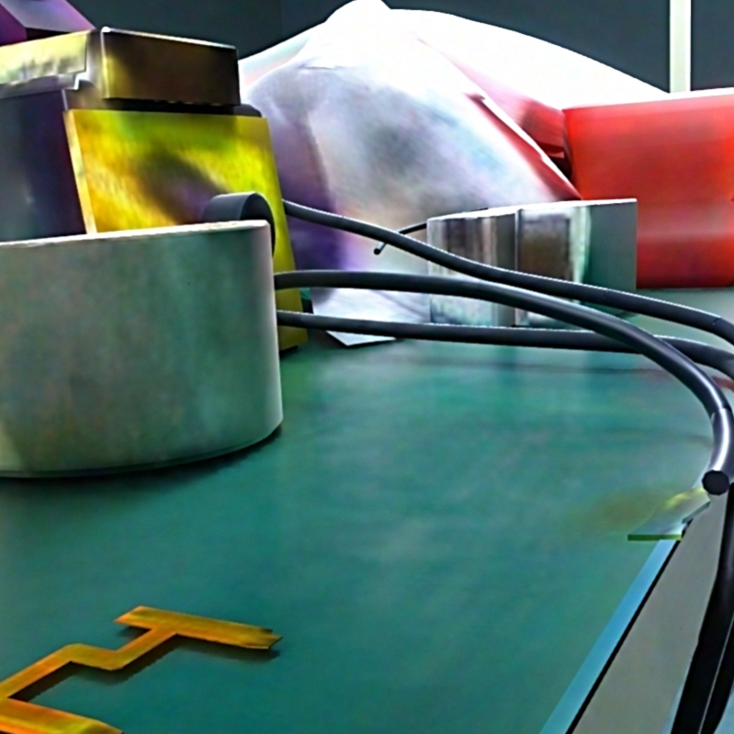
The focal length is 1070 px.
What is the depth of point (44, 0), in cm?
37.7
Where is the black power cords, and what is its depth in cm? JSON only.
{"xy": [669, 355], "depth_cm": 23.4}
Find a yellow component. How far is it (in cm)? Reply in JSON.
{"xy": [72, 727], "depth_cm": 11.4}
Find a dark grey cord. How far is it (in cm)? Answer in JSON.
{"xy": [411, 245], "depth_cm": 36.3}
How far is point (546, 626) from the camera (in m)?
0.137
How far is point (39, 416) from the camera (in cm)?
22.4
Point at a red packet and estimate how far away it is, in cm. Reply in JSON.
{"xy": [711, 135], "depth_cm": 51.3}
